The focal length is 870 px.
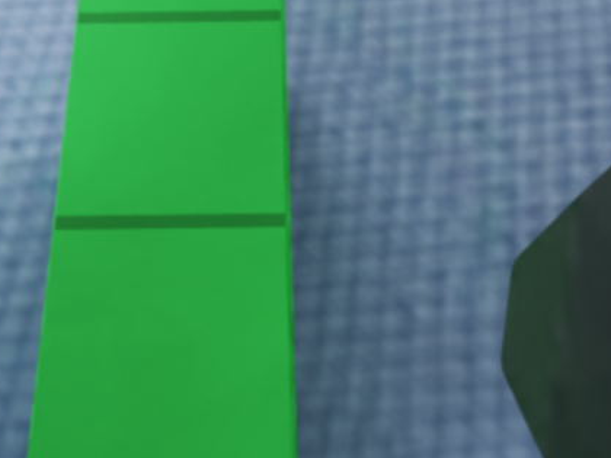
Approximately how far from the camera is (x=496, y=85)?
19.1 cm

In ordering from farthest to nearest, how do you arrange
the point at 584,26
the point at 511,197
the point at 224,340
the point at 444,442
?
1. the point at 584,26
2. the point at 511,197
3. the point at 444,442
4. the point at 224,340

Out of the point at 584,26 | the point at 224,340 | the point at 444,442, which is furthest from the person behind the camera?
the point at 584,26

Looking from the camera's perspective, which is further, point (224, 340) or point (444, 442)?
point (444, 442)

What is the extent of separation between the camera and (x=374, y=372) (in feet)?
0.53

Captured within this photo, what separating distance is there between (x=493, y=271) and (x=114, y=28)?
8.8 centimetres

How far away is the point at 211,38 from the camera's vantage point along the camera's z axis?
0.12 meters

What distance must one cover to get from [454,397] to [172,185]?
0.07 m

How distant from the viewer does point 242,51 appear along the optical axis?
0.395 ft

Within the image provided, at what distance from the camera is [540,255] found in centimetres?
7.4

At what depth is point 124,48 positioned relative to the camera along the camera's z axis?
120 mm

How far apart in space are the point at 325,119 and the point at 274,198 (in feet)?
0.25

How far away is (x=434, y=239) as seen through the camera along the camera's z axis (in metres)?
0.17

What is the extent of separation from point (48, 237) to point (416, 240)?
0.237 ft

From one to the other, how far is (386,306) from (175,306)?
71 millimetres

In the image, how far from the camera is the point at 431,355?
0.16 meters

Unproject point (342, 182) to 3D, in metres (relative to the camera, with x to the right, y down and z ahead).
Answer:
(0.007, -0.009, 0.178)

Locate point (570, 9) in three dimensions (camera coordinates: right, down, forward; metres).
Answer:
(0.060, -0.050, 0.201)

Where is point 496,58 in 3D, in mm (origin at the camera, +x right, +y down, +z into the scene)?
(42, -37, 194)

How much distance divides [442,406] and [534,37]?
3.46 inches

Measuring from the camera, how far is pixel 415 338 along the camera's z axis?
165 mm

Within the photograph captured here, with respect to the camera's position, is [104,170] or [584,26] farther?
[584,26]

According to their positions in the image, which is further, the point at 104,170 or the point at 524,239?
the point at 524,239
